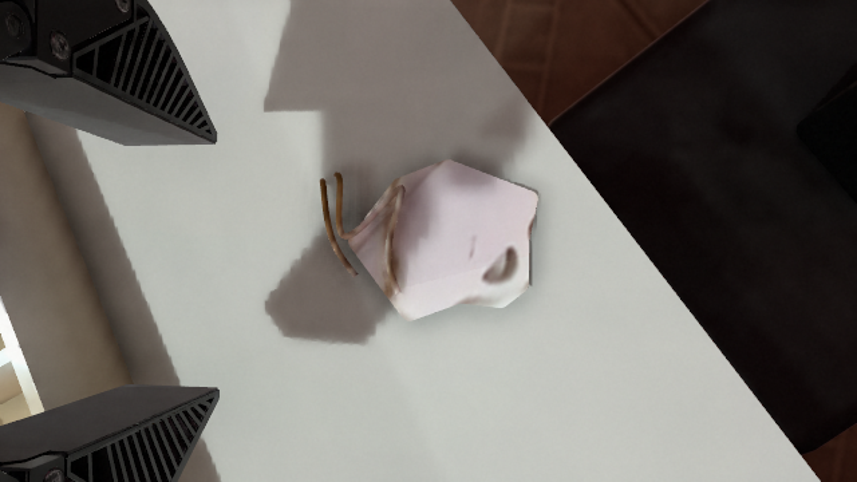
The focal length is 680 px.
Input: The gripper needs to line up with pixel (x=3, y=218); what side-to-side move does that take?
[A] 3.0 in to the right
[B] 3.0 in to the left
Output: B
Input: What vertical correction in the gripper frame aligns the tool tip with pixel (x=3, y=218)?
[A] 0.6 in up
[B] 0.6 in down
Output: A
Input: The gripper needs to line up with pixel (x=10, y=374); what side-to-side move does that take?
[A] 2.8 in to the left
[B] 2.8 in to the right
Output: A
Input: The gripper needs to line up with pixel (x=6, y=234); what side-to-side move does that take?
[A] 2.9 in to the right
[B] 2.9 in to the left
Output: B
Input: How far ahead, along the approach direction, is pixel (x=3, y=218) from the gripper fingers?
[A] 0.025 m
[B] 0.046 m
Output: A
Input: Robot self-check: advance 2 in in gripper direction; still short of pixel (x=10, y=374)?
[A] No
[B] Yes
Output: A
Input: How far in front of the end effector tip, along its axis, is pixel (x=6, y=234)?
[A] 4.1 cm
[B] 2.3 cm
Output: B
